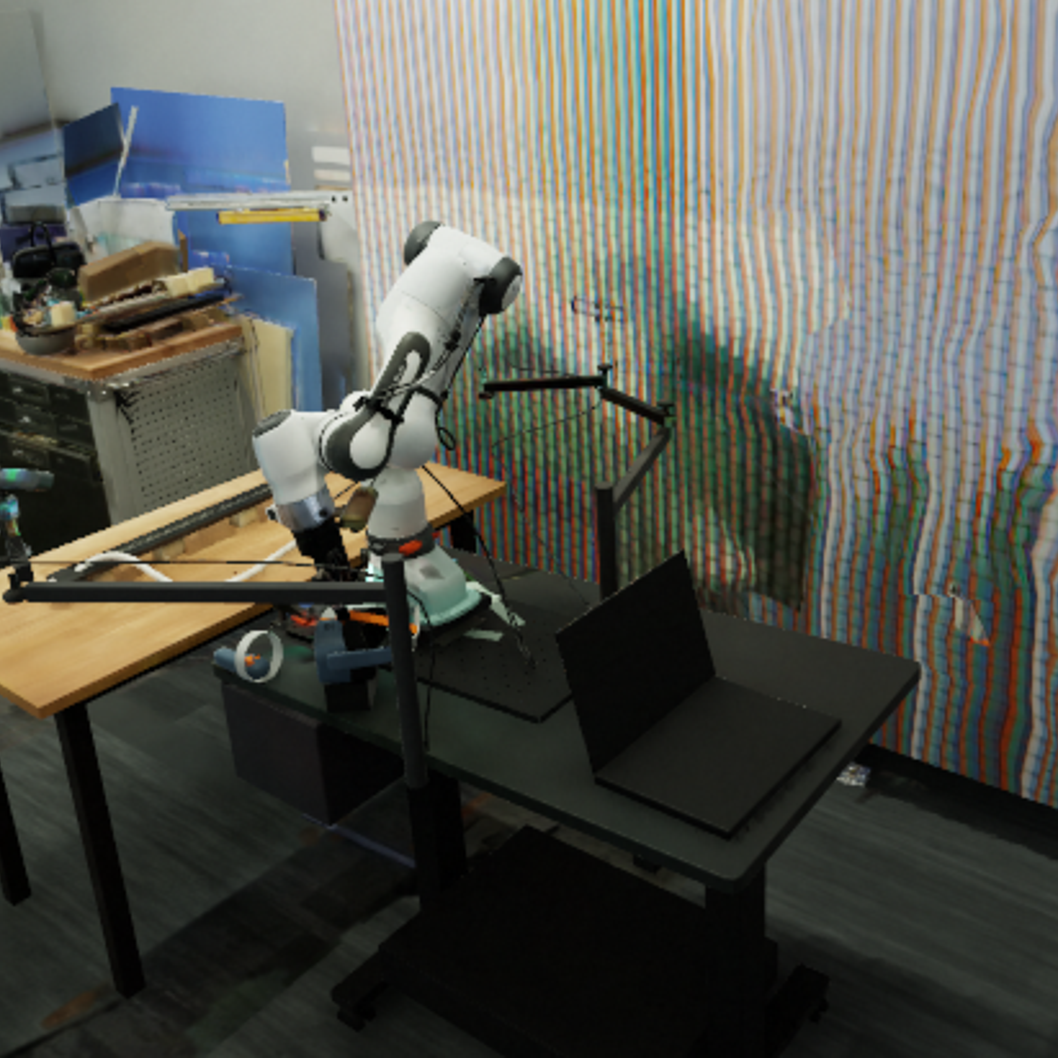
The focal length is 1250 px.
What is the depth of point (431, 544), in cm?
231.3
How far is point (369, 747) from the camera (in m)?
2.23
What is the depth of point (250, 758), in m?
2.29
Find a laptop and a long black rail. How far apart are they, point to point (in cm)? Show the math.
Laptop: pixel (724, 776), depth ≈ 186.3 cm
Long black rail: pixel (155, 544), depth ≈ 265.2 cm
Gap across the image ≈ 115.0 cm
Depth gap = 265.2 - 186.3 = 78.9 cm
Straight-line distance = √(gap across the image² + depth gap²) = √(115.0² + 78.9²) = 139.5 cm
